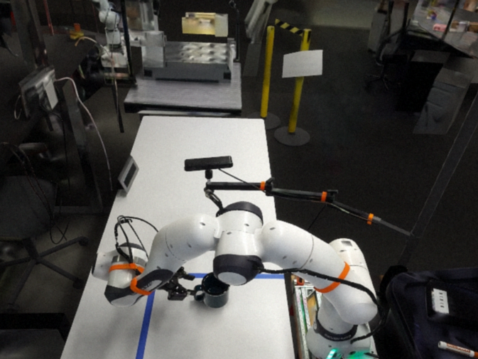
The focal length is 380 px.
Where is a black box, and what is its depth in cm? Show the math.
Pixel: (454, 305)
Edge pixels: (450, 325), (460, 286)
Apparent span = √((460 - 450)² + (325 - 286)²) = 40 px
Physical span ≈ 12.5 cm
Depth = focal length · physical span / apparent span = 380 · 12.5 / 40 = 118.8 cm
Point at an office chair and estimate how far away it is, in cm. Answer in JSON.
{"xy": [13, 214], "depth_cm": 193.5}
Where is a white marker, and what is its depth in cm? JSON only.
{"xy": [464, 351], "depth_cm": 107.1}
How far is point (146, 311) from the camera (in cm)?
137.3
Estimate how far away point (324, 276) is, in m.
0.857
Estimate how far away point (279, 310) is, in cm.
140.9
